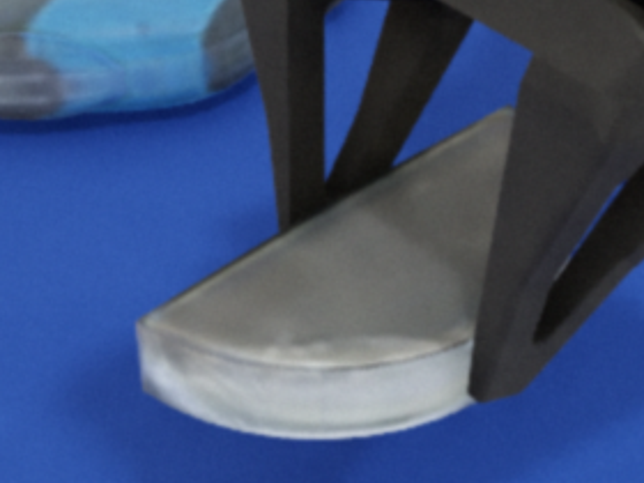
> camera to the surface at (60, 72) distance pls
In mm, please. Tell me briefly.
444 mm from the camera.
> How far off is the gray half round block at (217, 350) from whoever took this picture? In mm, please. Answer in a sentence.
I'd say 293 mm.
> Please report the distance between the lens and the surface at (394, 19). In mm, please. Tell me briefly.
Around 332 mm.
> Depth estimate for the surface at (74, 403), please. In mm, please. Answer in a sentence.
That's 372 mm.
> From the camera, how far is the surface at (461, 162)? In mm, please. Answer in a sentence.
The camera is 336 mm from the surface at (461, 162).
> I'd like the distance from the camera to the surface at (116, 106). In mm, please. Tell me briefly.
Maybe 457 mm.
